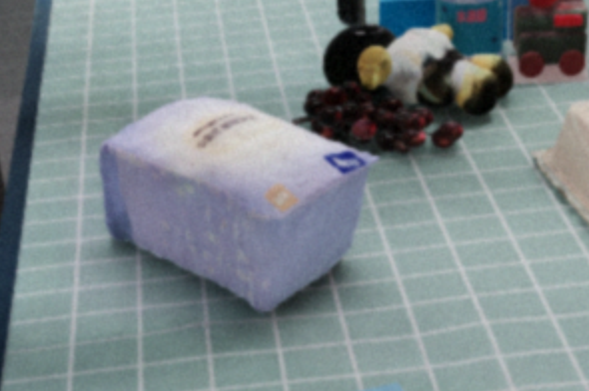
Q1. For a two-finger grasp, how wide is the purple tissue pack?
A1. 12.9 cm

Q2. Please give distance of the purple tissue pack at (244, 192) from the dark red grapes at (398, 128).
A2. 28.4 cm

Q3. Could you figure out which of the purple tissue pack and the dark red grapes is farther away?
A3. the dark red grapes

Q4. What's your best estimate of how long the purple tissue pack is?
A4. 20.5 cm

